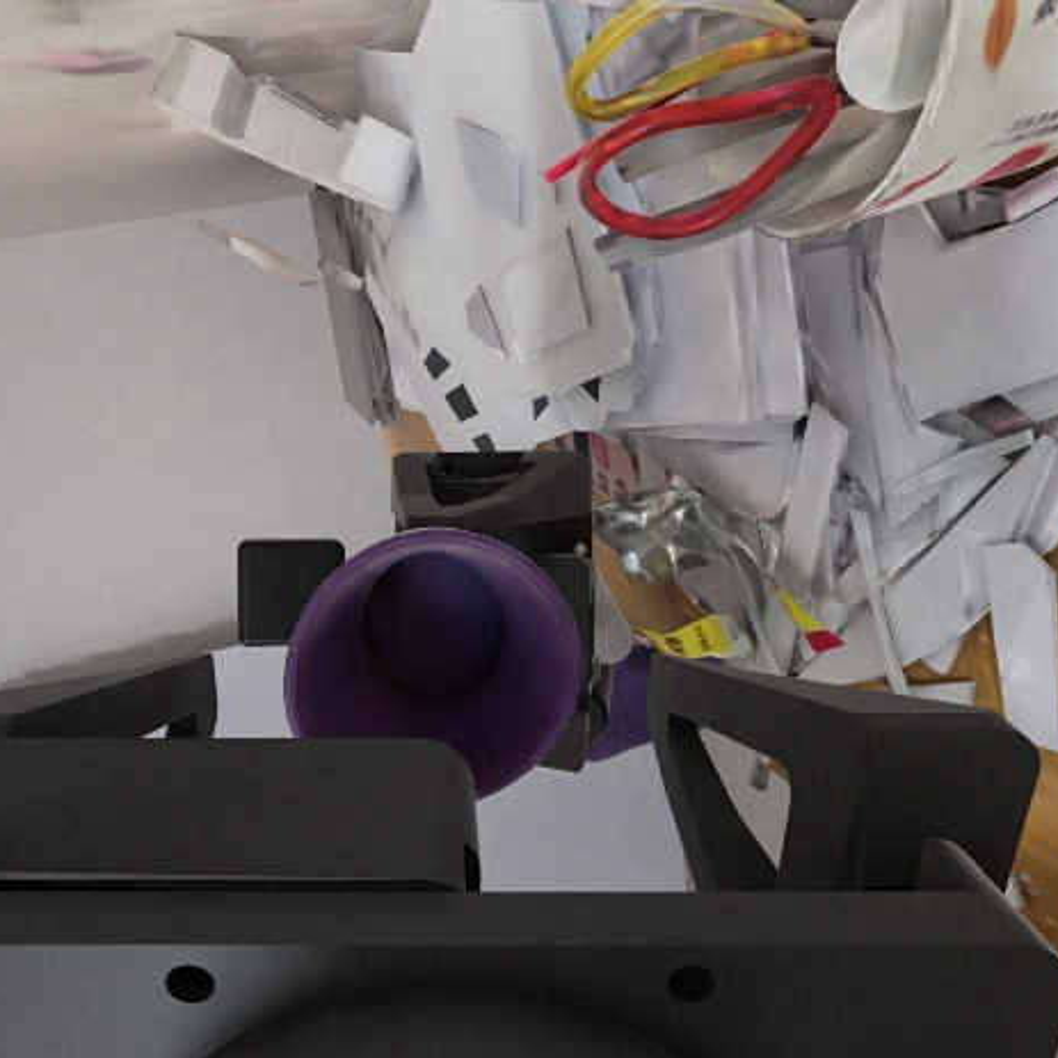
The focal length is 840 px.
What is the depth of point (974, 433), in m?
0.35
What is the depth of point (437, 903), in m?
0.07
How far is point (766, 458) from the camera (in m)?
0.48
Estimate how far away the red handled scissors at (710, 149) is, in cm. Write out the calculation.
Physical span: about 4.6 cm
Endpoints: (698, 98), (728, 220)
Span in pixels = sqrt((728 - 698)^2 + (220 - 98)^2) = 126 px
Distance = focal length * physical span / span in pixels = 840 * 4.6 / 126 = 30.7 cm
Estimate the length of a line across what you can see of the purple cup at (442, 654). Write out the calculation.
Physical span: about 6.3 cm
Endpoints: (306, 607), (575, 701)
Span in pixels = sqrt((575 - 306)^2 + (701 - 607)^2) = 285 px
